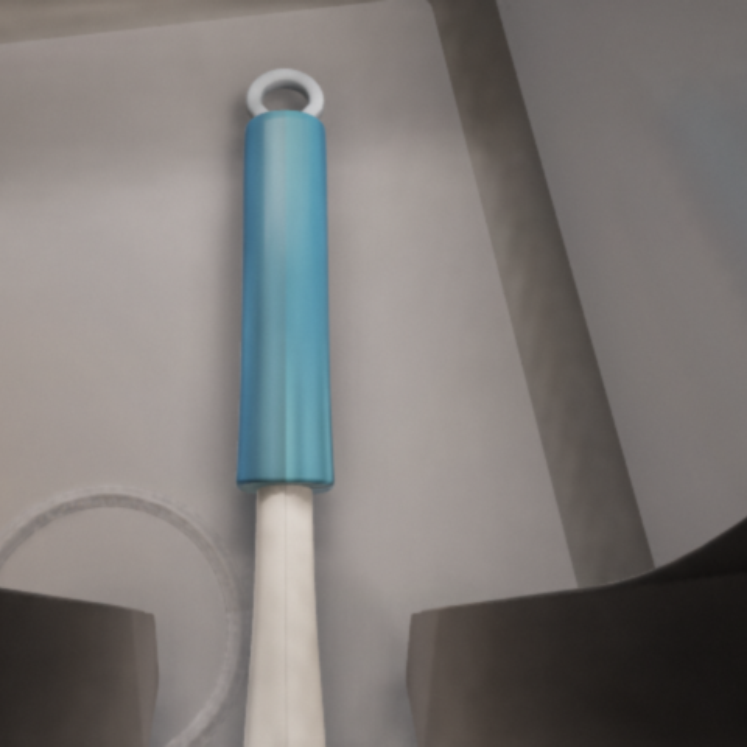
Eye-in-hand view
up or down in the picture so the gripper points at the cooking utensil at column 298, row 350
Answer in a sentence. Nudge it up.
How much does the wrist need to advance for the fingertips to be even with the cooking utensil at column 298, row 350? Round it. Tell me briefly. Looks like 2 cm.
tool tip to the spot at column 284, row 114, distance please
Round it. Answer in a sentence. The spot at column 284, row 114 is 8 cm away.
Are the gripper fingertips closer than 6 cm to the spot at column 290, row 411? yes
